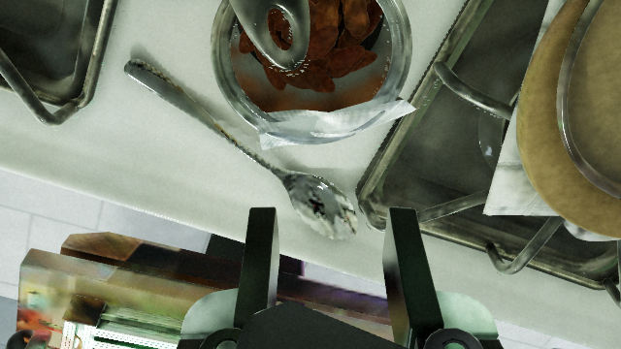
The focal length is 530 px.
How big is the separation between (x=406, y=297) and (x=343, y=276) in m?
1.566

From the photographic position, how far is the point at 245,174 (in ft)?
1.127

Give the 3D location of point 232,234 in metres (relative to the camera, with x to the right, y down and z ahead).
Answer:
(-0.052, 0.040, 0.355)

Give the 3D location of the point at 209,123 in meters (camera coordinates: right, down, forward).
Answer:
(-0.059, -0.030, 0.312)

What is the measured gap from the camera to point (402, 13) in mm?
218

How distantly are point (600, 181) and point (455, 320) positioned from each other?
20.0 centimetres

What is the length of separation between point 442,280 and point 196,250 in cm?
127.4

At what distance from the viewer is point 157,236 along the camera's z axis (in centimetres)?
154.6

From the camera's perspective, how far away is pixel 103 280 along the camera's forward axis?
634 millimetres

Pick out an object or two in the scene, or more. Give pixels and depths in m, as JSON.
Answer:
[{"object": "stove grate", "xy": [17, 88], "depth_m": 0.266}, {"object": "almond", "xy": [318, 49], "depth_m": 0.256}, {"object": "white cloth", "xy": [502, 199], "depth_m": 0.305}, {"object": "spoon", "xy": [320, 193], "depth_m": 0.350}]

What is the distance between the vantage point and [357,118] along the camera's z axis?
0.798ft

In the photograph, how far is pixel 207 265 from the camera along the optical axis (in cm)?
71.6

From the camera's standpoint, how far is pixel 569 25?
0.788 feet

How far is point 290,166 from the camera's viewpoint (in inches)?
13.37

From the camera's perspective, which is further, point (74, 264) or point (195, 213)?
point (74, 264)

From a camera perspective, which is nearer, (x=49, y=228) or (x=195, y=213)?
(x=195, y=213)

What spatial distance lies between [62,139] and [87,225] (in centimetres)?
129.8
